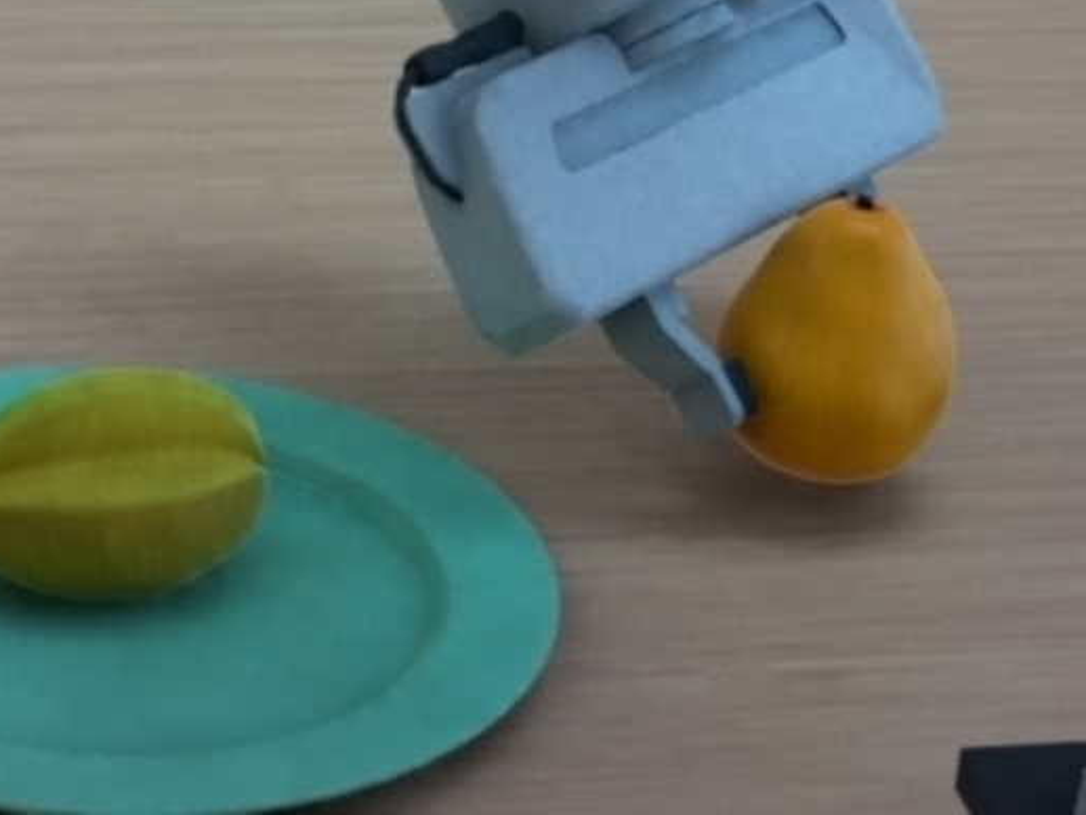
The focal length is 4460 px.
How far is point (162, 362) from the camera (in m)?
1.39
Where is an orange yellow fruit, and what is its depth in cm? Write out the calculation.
Position in the image: (849, 414)
Edge pixels: (805, 212), (863, 480)
Size in pixels = √((863 − 805)² + (480 − 212)²) = 274 px
True size ≈ 8.0 cm
Depth = focal length × true size / size in pixels = 4460 × 8.0 / 274 = 130.2 cm
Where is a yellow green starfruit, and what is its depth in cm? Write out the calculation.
Position in the image: (118, 446)
Edge pixels: (95, 372), (95, 598)
Size in pixels = 598 − 372 = 226 px
True size ≈ 6.2 cm
Depth = focal length × true size / size in pixels = 4460 × 6.2 / 226 = 122.4 cm
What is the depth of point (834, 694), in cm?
122.8
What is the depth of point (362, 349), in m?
1.40
